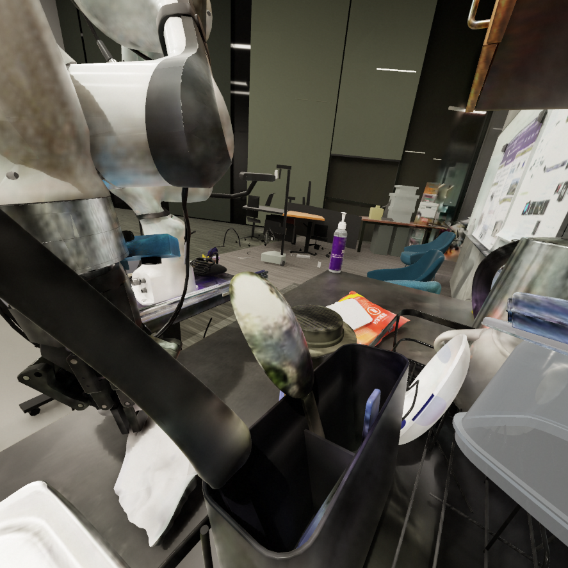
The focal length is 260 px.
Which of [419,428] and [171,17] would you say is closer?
[419,428]

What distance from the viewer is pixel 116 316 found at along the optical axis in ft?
0.248

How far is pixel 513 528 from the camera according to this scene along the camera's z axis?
0.204 metres

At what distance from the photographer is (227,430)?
10.0 centimetres

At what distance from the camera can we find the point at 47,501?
22.2cm

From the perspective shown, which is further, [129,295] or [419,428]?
[129,295]

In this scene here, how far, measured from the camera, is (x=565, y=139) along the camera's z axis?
45.05 inches

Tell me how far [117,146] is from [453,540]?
1.388 feet

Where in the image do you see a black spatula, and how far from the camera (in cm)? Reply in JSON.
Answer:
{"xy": [217, 437], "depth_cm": 9.7}

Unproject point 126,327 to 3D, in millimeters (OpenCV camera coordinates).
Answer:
(-46, 13, 78)

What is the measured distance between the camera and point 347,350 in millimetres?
214

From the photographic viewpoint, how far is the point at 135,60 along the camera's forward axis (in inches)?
20.52

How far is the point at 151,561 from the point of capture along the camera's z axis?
0.623 ft

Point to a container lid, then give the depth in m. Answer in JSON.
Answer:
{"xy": [547, 322], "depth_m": 0.138}

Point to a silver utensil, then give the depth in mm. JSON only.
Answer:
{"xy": [268, 340], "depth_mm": 136}

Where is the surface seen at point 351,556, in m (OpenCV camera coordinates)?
(0.035, 0.140, 0.123)

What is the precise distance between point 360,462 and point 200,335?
2054mm

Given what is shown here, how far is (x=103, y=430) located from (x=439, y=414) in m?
0.347

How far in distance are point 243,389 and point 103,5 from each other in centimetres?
47.7

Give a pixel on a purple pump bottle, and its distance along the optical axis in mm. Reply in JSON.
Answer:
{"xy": [339, 250], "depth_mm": 900}

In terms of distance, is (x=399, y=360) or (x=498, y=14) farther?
(x=498, y=14)
